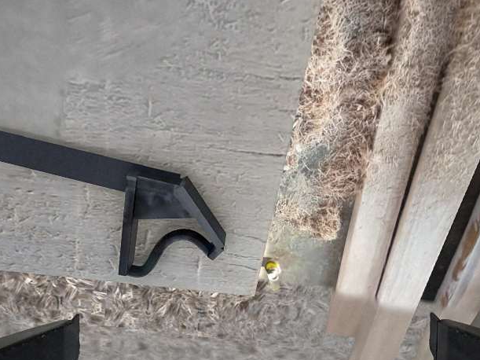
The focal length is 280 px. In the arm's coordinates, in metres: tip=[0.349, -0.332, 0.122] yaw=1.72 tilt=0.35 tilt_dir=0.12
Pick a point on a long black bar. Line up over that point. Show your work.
Long black bar: pixel (163, 195)
Going straight down, the gripper lands at: (251, 135)
Gap right in the picture ≈ -0.071 m
Gap up in the picture ≈ -0.046 m
Picture right, in the arm's axes = (cos(yaw), sin(yaw)) = (cos(1.72), sin(1.72)) = (-0.149, 0.989)
Picture up, in the arm's axes = (-sin(yaw), cos(yaw)) = (-0.989, -0.149)
Move = gap right × picture right + gap up × picture up = -0.071 × (-0.149, 0.989) + (-0.046) × (-0.989, -0.149) = (0.056, -0.063) m
Goal = tip + move = (0.349, -0.332) + (0.056, -0.063) = (0.405, -0.395) m
Length of the move = √(0.056² + (-0.063)²) = 0.084 m
Already lined up (within 0.02 m)? 0.084 ≥ 0.02, so no
